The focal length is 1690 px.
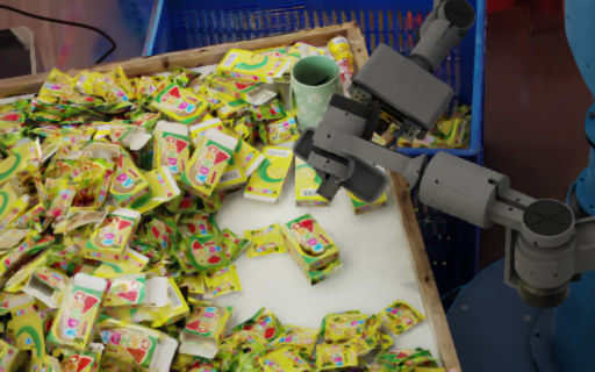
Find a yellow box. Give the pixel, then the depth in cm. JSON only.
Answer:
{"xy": [231, 69], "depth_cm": 286.8}

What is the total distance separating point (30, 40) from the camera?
10.937 ft

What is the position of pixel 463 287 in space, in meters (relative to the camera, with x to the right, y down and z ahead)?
(0.312, 0.192, 3.185)

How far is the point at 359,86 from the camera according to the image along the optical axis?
2.533 meters

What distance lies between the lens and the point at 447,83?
11.792 ft

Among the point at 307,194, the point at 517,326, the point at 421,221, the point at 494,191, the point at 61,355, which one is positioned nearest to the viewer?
the point at 494,191

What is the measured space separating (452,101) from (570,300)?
2.849 ft

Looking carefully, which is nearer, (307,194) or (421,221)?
(307,194)

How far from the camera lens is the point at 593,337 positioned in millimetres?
2823

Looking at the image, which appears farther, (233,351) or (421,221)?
(421,221)

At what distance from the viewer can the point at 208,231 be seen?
2.689 m

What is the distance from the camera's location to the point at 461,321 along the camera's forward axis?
303.1 centimetres

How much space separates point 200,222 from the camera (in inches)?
106.20

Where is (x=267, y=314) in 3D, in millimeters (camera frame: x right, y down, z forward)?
(-45, 194, 2560)

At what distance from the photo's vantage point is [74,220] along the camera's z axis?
8.296ft

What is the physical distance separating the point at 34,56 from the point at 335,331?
1.092 meters

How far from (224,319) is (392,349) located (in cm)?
25.5

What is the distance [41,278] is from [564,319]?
93.4 centimetres
